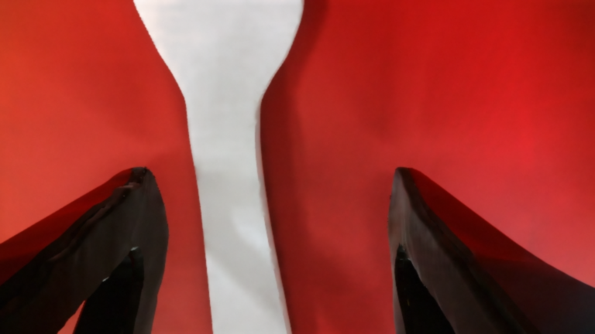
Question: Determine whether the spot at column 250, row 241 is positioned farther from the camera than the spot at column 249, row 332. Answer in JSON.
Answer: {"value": false}

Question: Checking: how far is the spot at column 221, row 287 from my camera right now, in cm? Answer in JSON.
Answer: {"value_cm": 10.7}

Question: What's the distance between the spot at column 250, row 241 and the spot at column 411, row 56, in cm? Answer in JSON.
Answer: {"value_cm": 4.5}

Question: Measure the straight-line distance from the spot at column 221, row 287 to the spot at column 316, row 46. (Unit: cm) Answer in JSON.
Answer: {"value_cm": 5.6}

